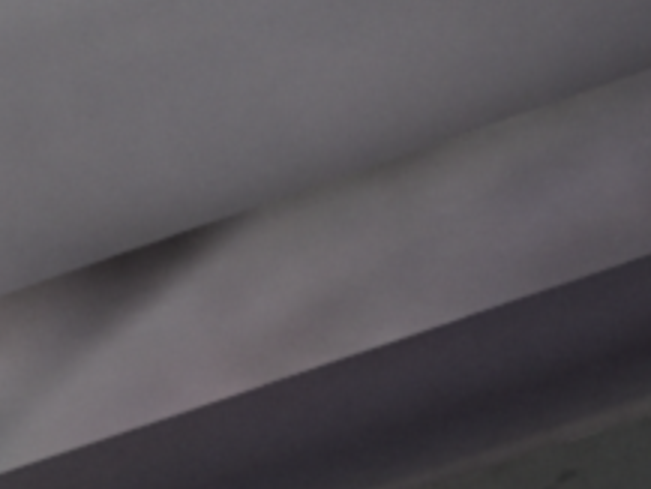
Tell me the distance between the surface at (196, 412) and the surface at (61, 157). Give it in cm. 2.7 cm
Please report the distance between the lens and the surface at (85, 94). Give it in cm. 18.6 cm
i need the depth for the surface at (628, 298)
Give it in cm. 16.9 cm
What depth does the camera see the surface at (61, 157) at, in cm? 18.9 cm
What is the direct line distance between the surface at (391, 4) and the surface at (85, 94), in cm? 2.7 cm
Tell me the distance from the viewpoint to the surface at (196, 412). Give it in cm. 17.7 cm
Estimate the distance between the camera and the surface at (442, 331). Give it in cm. 17.3 cm
